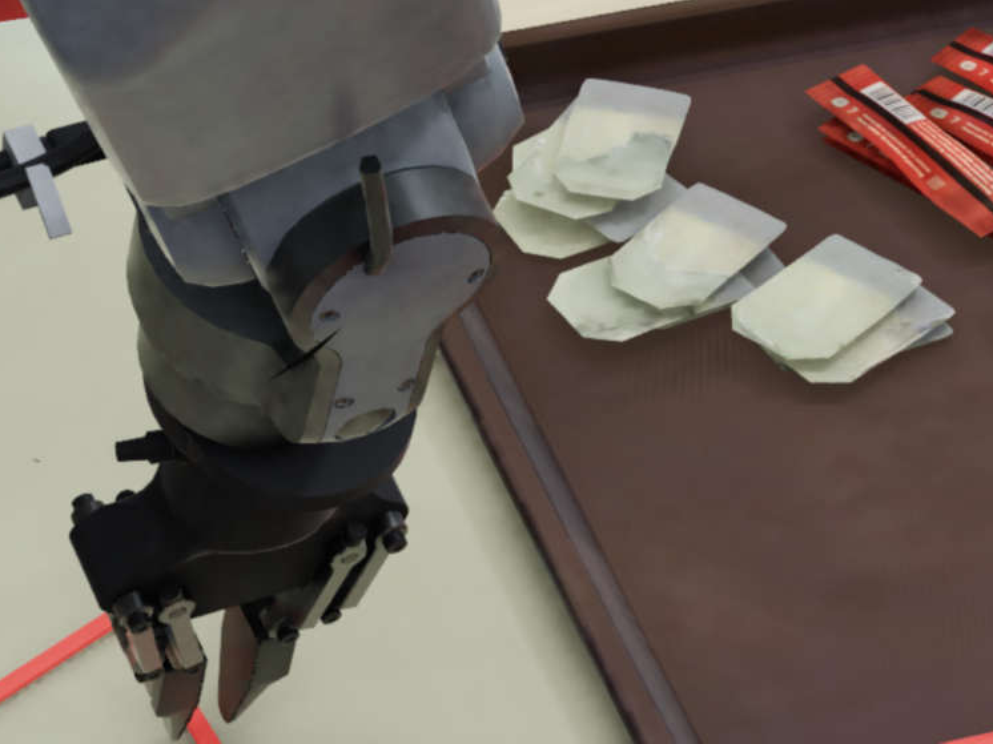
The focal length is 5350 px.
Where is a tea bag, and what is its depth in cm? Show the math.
Pixel: (631, 157)
Endpoints: (568, 123), (670, 157)
Span in the image = √((670 - 568)² + (157 - 123)²) = 108 px
Actual span ≈ 3.7 cm
Depth = focal length × actual span / span in the image = 5350 × 3.7 / 108 = 183.3 cm
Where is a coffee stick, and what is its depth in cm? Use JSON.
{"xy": [925, 148], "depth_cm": 177.9}
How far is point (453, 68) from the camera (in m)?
1.218
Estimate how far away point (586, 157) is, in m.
1.763
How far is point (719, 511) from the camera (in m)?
1.663
